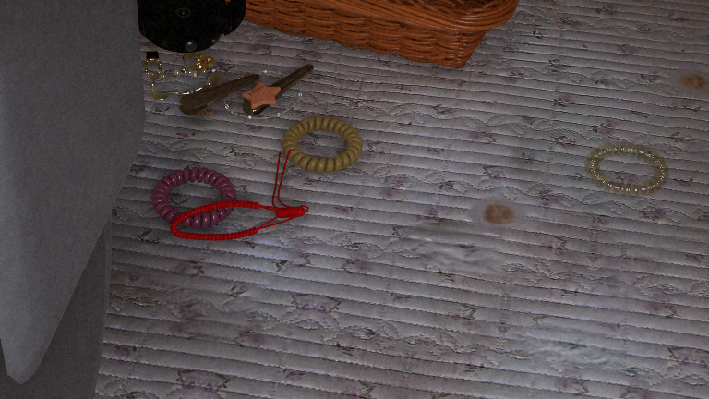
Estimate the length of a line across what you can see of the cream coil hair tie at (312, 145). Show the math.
True size ≈ 5.3 cm
Opposite edges: (282, 145), (362, 145)
Size in the image = 362 - 282 = 80 px
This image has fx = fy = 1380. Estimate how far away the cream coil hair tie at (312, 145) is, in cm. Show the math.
Distance from the camera = focal length × true size / size in the image = 1380 × 5.3 / 80 = 91.4 cm
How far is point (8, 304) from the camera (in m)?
0.313
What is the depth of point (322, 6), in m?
0.964
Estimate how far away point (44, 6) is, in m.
0.301
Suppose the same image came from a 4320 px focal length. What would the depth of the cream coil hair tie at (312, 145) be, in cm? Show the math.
Distance from the camera = focal length × true size / size in the image = 4320 × 5.3 / 80 = 286.2 cm
